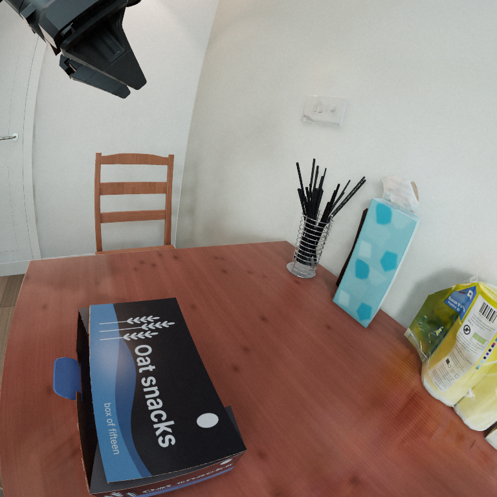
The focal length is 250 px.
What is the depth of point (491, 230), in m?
0.341
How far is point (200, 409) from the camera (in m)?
0.195
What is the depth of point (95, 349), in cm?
21.9
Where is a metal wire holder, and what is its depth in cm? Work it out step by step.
Position in the image: (307, 272)
Endpoints: (298, 276), (320, 209)
Apparent span = sqrt((320 - 298)^2 + (276 - 209)^2) = 71 px
True span: about 19.1 cm
Depth = focal length * true span / apparent span = 250 * 19.1 / 71 = 67.3 cm
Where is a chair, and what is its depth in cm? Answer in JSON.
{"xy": [149, 186], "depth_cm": 117.3}
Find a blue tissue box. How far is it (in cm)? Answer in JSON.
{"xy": [394, 220], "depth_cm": 42.8}
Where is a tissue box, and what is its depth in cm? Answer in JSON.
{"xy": [362, 301], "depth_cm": 50.3}
